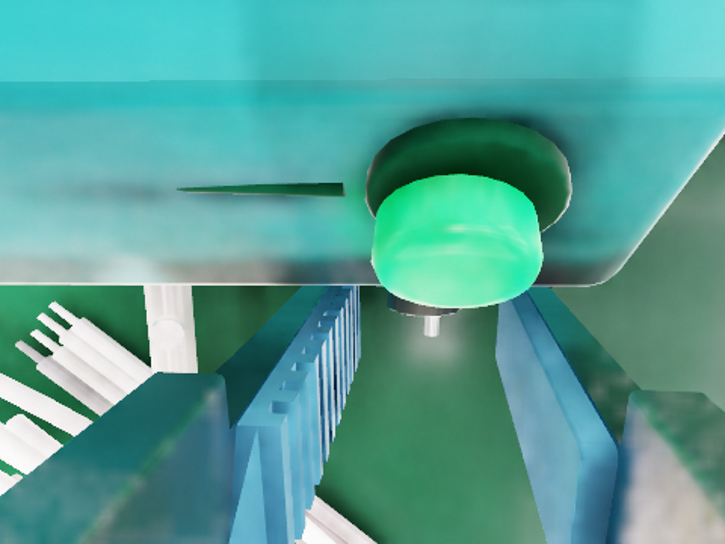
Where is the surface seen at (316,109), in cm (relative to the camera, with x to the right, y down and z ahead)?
(-0.3, -1.2, 3.6)

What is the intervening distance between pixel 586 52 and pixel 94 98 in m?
0.036

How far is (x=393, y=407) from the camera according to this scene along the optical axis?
0.111 metres

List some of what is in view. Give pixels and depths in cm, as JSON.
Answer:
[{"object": "white wire", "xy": [114, 392], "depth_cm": 11.7}]

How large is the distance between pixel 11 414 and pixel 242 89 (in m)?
0.128

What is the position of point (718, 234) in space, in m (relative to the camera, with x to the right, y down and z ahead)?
(0.073, -0.008, 0.092)

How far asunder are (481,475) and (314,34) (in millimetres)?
106

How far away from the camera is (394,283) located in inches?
1.67

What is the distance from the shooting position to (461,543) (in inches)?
4.57

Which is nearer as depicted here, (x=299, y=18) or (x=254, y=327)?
(x=299, y=18)

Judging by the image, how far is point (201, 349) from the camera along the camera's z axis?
11.5 centimetres

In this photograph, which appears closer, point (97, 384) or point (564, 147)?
point (564, 147)

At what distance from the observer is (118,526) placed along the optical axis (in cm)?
2.7

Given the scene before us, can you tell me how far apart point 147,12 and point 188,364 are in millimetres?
54

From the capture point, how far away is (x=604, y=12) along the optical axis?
3.1 centimetres

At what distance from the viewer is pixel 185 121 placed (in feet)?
0.125

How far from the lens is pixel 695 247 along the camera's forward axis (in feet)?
0.306
